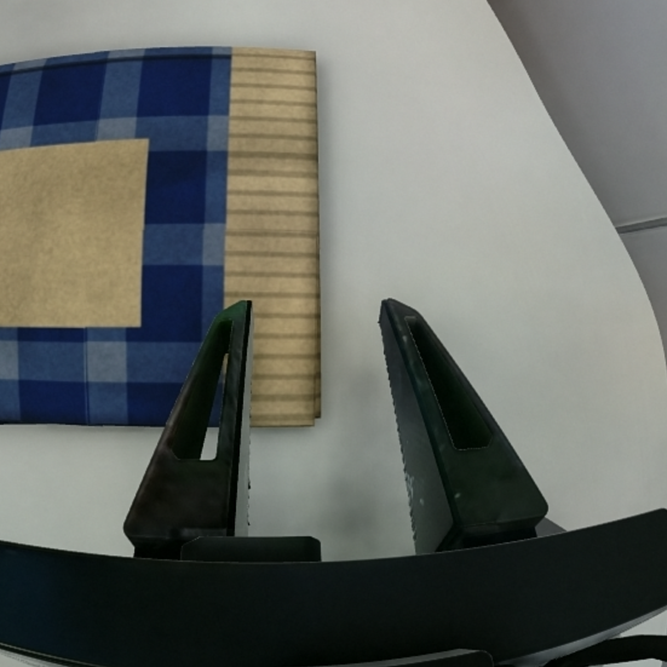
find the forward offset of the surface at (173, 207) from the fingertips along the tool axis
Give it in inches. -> 1.8
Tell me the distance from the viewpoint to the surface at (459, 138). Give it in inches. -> 6.7
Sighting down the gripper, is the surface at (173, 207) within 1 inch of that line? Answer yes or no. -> no
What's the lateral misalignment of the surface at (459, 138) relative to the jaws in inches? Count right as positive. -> 2.6
